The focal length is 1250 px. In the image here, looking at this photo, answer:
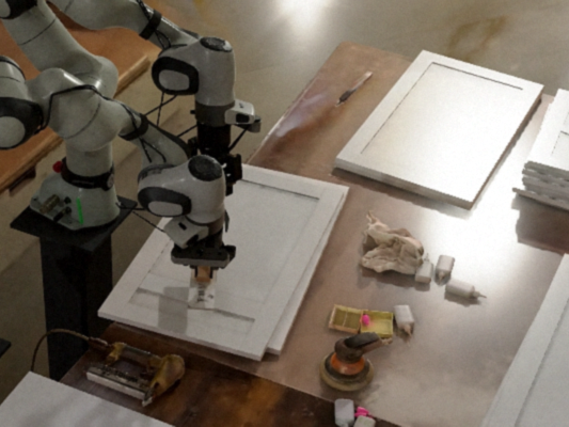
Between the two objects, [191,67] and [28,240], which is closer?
[191,67]

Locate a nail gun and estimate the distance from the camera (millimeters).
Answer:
(119, 380), 2658 millimeters

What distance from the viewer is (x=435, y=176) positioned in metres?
3.32

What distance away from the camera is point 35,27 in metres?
2.79

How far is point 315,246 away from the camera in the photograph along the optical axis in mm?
3053

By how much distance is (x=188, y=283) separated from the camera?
2.92 meters

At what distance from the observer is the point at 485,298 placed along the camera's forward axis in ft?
9.79

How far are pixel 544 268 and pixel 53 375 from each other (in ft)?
4.46

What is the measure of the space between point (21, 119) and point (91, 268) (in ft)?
3.12

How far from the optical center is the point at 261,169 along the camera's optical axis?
3322mm

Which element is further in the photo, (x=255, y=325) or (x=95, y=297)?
(x=95, y=297)

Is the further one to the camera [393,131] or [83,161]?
[393,131]

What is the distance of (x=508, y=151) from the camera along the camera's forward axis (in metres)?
3.48

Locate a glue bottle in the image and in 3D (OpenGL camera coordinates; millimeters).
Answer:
(460, 290), at (421, -185, -2973)

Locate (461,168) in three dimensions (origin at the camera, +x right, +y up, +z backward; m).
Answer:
(0.479, 0.123, -3.359)

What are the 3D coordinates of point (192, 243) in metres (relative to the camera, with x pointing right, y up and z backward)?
(-0.197, -0.065, -2.674)

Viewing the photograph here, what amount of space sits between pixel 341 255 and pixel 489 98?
0.85 m

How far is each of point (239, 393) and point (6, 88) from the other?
840 millimetres

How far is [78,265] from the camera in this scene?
3141mm
